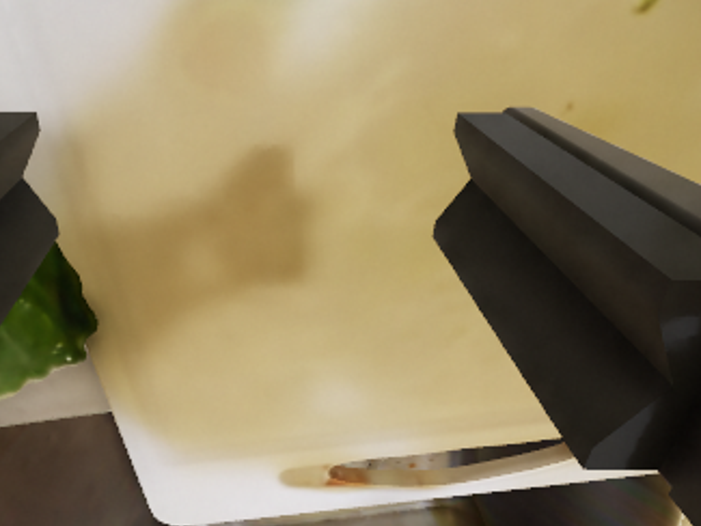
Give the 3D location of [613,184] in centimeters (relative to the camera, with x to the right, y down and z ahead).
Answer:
(2.8, -0.8, 7.0)

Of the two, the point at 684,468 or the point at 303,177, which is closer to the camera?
the point at 684,468

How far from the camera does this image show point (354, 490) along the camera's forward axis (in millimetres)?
286

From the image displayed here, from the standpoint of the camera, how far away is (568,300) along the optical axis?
7.1 cm

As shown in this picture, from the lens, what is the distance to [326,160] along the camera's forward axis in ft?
0.660

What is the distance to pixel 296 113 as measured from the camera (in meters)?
0.192

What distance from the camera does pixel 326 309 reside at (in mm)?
231

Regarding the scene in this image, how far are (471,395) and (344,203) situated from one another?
11.3cm

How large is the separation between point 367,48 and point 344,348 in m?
0.117

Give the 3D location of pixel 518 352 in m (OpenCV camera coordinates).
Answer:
(0.019, 0.011, 0.074)

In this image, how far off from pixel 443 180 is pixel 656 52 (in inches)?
2.82

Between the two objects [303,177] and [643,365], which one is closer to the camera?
[643,365]

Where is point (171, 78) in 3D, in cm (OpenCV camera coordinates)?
(-5.8, -5.9, 17.8)

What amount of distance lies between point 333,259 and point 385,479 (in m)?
0.135

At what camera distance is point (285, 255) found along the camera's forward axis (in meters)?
0.216

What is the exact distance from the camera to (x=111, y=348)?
0.728ft

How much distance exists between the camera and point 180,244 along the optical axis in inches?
8.10

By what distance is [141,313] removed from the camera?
217 mm

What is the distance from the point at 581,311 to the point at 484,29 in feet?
0.475

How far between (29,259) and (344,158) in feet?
0.444
